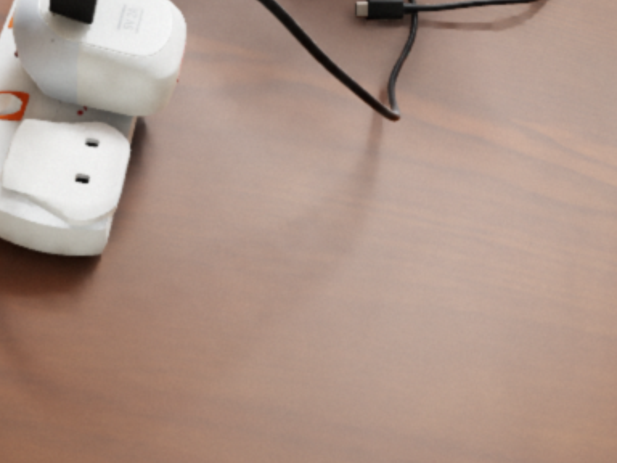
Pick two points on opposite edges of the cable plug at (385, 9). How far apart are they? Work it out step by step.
Physical span ≈ 3.9 cm
Opposite edges: (355, 9), (419, 9)
Span in the image = 419 − 355 = 64 px
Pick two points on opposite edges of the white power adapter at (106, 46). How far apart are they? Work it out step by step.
Physical span ≈ 6.6 cm
Opposite edges: (13, 28), (181, 61)
Span in the image = √((181 − 13)² + (61 − 28)²) = 171 px
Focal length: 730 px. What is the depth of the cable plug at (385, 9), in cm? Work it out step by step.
Distance from the camera = focal length × physical span / span in the image = 730 × 3.9 / 64 = 44.5 cm
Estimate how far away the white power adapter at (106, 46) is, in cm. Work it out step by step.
Distance from the camera = focal length × physical span / span in the image = 730 × 6.6 / 171 = 28.2 cm
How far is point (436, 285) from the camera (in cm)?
34.9
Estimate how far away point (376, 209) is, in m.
0.361
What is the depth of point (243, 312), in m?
0.313
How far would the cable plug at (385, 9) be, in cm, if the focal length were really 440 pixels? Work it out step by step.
Distance from the camera = focal length × physical span / span in the image = 440 × 3.9 / 64 = 26.8 cm
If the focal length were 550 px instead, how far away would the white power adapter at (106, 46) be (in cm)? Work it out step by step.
Distance from the camera = focal length × physical span / span in the image = 550 × 6.6 / 171 = 21.2 cm
